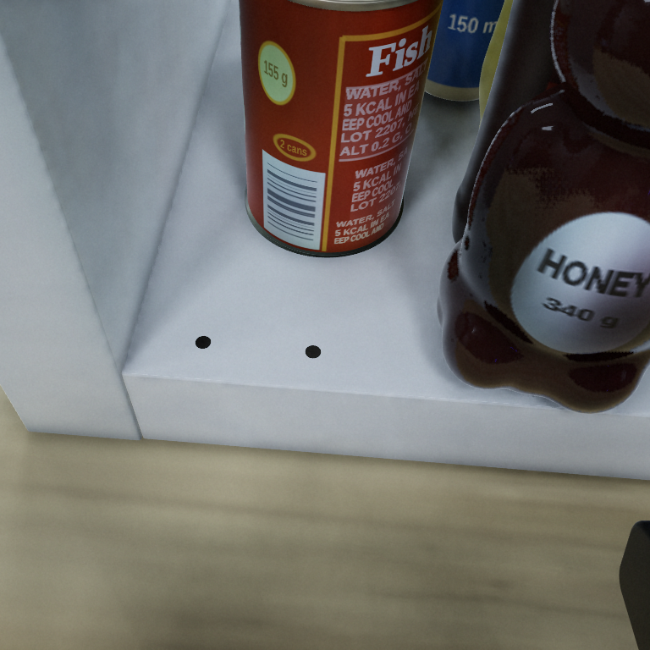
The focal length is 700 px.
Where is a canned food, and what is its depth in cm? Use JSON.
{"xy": [305, 118], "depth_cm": 18.2}
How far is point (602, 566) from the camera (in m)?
0.203
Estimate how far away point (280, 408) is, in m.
0.203
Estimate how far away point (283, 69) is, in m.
0.174
